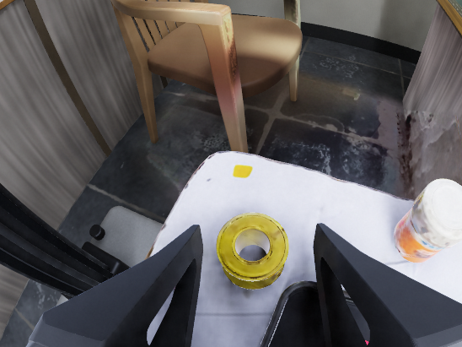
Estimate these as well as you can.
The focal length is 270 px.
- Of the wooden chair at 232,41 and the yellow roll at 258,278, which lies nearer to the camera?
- the yellow roll
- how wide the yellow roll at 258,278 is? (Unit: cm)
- roughly 3.1 centimeters
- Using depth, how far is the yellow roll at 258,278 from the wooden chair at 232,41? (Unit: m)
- roughly 0.559 meters
